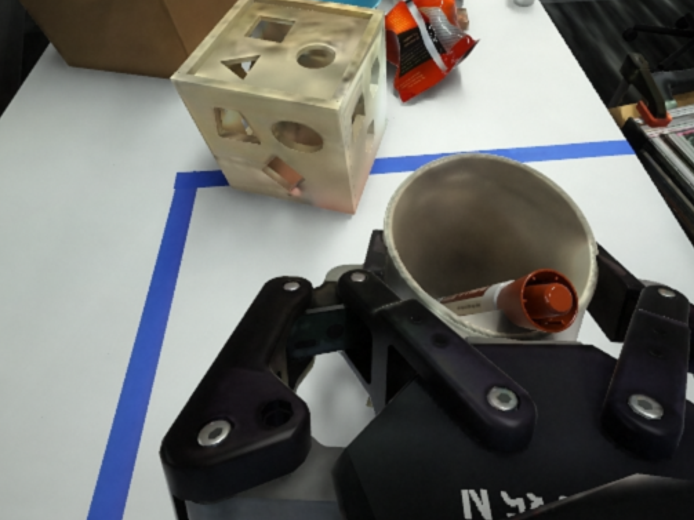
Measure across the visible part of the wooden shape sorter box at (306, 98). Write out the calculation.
Actual size: about 20.8 cm
Opposite edges: (176, 71), (387, 116)
Size in pixels = sqrt((387 - 176)^2 + (116 - 71)^2) = 216 px
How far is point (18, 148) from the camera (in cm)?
46.1
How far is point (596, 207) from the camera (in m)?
0.42
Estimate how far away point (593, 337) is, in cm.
33.9
